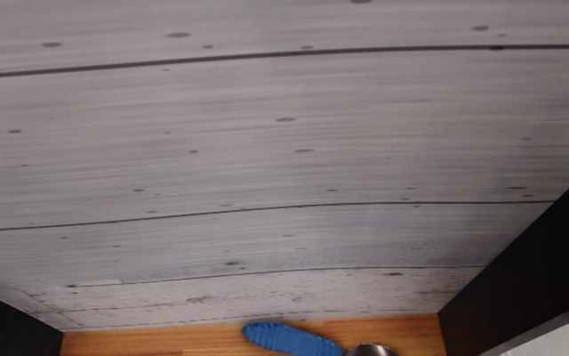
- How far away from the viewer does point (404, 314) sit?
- As far as I can tell, point (404, 314) is 15.3 inches from the camera.
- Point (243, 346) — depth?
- Point (243, 346) has a depth from the camera of 14.9 inches.
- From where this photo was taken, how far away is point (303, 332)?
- In this image, the depth of point (303, 332) is roughly 14.5 inches.
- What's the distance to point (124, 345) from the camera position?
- From the lens, point (124, 345) is about 14.9 inches away.
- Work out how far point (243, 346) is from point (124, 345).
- The distance from point (243, 346) to point (124, 345) is 4.0 inches.
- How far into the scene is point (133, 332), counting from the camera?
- Point (133, 332) has a depth from the camera of 15.2 inches.
